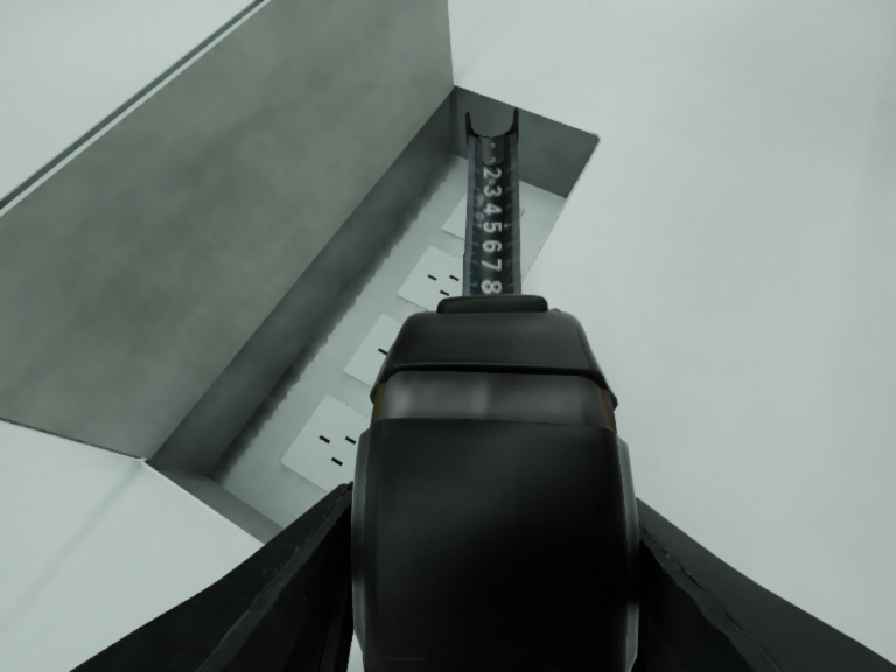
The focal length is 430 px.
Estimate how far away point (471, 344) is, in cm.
7.4
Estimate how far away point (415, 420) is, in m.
0.065
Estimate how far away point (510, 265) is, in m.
0.169
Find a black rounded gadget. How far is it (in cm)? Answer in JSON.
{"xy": [532, 564], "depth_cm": 5.6}
